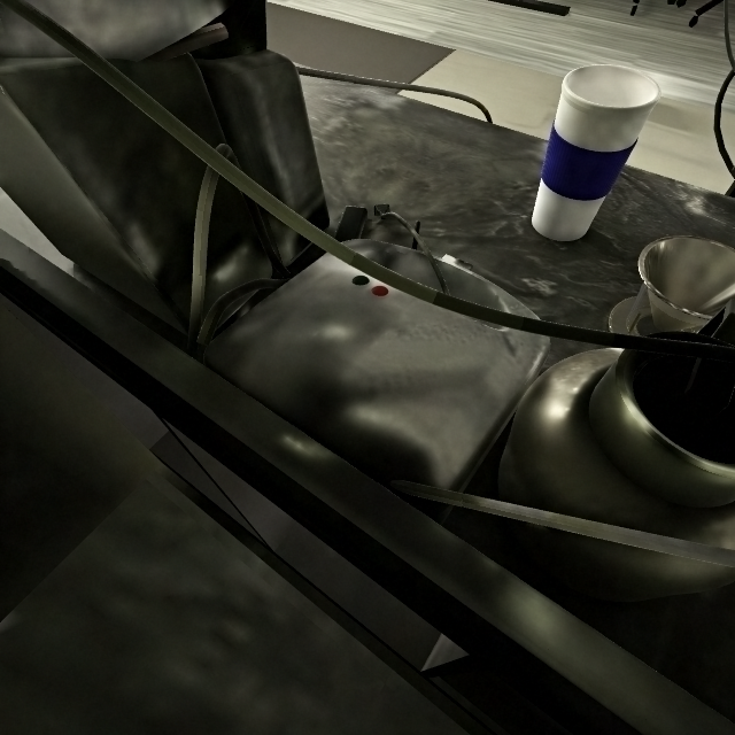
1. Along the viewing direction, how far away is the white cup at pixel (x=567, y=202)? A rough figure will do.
approx. 51 cm
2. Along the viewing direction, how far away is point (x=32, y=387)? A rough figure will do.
approx. 90 cm
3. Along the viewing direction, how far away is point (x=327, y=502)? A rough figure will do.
approx. 29 cm
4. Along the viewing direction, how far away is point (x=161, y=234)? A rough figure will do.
approx. 38 cm
